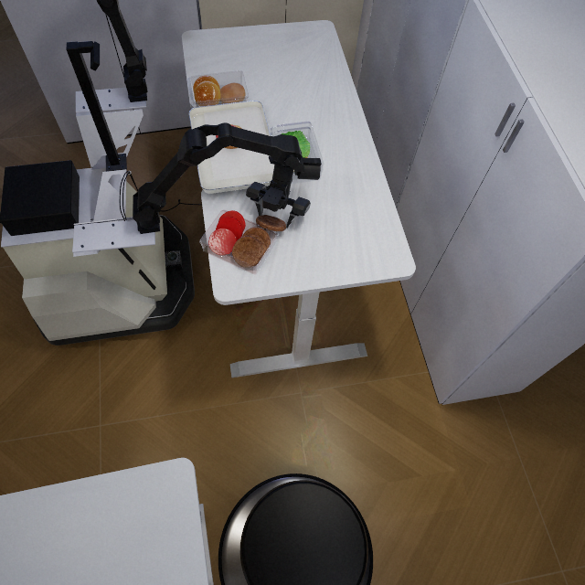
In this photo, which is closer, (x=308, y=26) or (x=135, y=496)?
(x=135, y=496)

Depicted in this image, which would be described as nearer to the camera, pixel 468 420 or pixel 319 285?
pixel 319 285

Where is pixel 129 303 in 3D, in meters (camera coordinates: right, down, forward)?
(-0.657, 0.046, 2.112)

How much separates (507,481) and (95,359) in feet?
5.796

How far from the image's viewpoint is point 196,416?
2.150 m

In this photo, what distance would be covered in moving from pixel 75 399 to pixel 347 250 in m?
1.340

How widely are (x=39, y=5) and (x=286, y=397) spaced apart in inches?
75.65

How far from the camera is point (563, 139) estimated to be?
1246mm

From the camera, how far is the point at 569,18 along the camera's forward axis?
1472mm

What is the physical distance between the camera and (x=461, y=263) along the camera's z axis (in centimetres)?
181.5

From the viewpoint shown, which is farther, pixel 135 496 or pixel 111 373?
pixel 111 373

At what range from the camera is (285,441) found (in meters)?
2.115

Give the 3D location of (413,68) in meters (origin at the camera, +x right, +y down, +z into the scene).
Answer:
(0.458, -0.849, 1.984)

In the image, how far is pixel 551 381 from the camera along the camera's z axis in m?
2.283

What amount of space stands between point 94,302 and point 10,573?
41.14 inches

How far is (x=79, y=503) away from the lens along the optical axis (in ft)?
3.983

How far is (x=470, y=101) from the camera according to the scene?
62.97 inches
